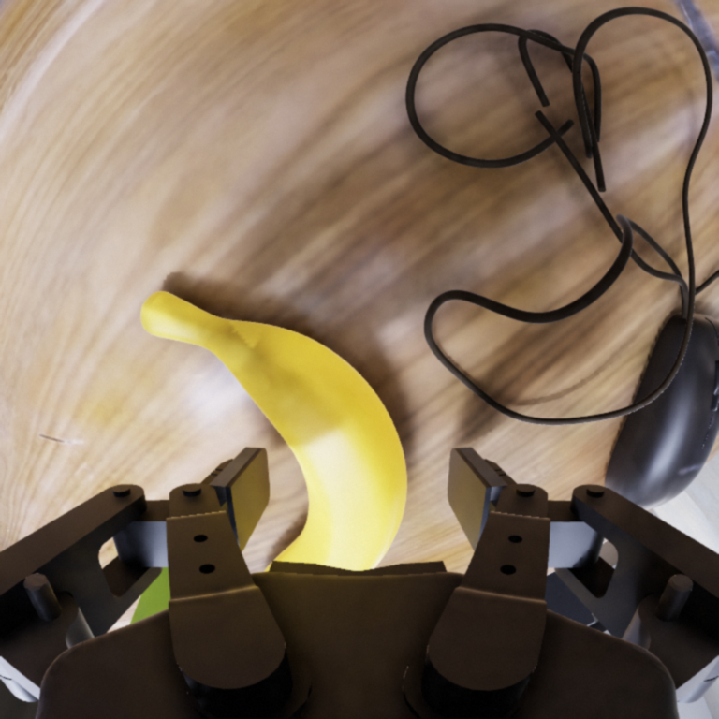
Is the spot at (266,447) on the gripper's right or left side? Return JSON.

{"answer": "left"}

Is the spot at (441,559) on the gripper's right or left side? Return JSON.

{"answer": "right"}

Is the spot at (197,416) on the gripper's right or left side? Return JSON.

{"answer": "left"}

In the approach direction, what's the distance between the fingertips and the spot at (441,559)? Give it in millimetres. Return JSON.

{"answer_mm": 45}

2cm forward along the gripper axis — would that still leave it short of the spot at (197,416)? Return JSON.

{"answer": false}

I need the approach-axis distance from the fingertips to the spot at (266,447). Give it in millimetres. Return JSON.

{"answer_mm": 14}

